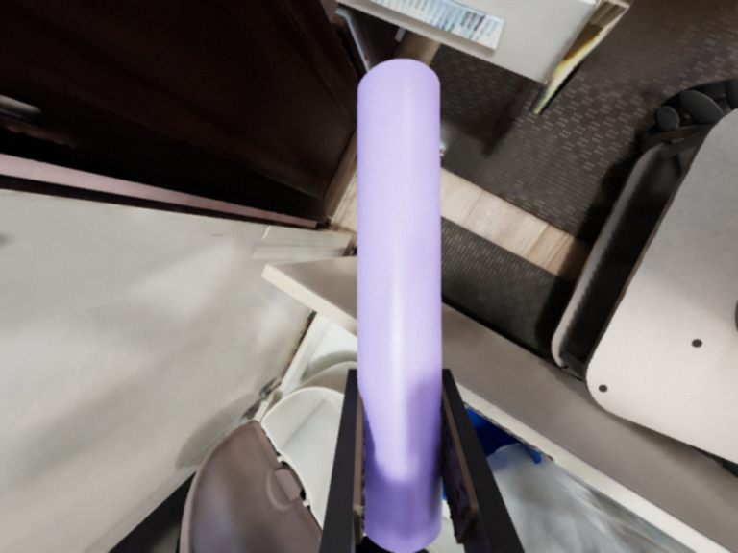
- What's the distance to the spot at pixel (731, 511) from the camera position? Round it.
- roughly 31 cm
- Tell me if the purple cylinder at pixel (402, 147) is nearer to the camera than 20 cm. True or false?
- true
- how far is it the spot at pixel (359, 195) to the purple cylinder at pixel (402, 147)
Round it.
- roughly 2 cm
